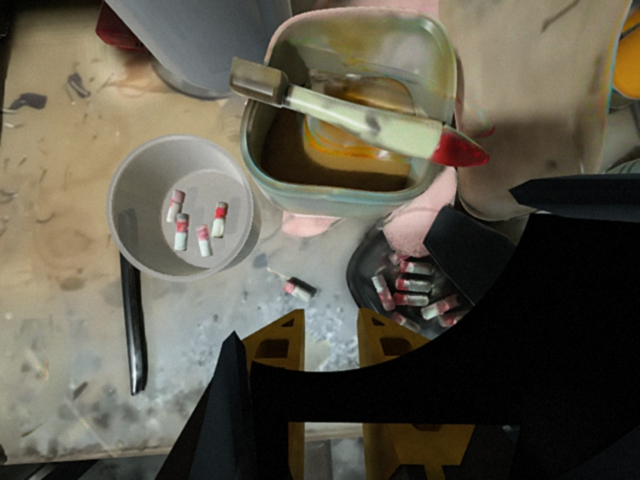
how far away is the spot at (296, 57) from the camera in this shot
Measure in mm.
151 millimeters

how far away is the spot at (561, 94) from the camera in this shot
Measure in mm.
128 millimeters

how far away is the glue brush seen at (242, 82) from the camera in this shot
Measure in mm.
113 millimeters

how far away is the spot at (507, 250) from the camera in this shot
Measure in mm.
168 millimeters

how far away is the spot at (420, 105) from the camera in this shot
Measure in mm.
166 millimeters

how far away is the spot at (317, 173) from the camera in this shot
Measure in mm.
169 millimeters

